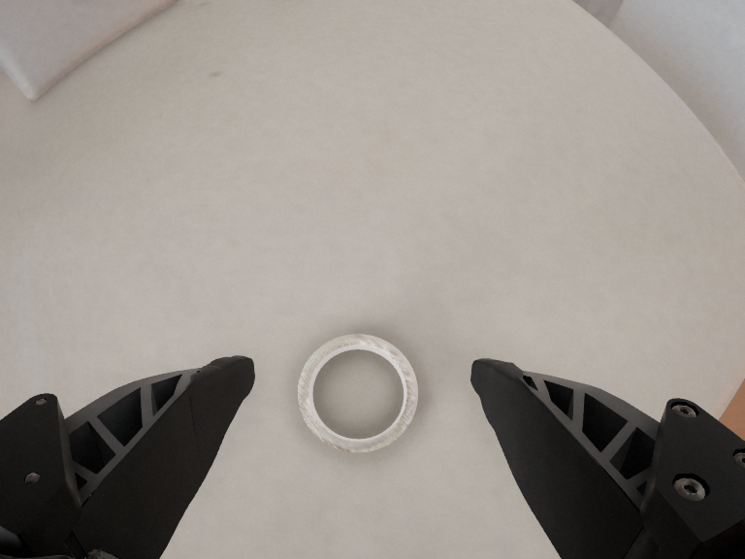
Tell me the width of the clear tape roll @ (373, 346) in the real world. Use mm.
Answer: 45 millimeters.
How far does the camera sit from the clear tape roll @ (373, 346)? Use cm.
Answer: 14.4 centimeters.
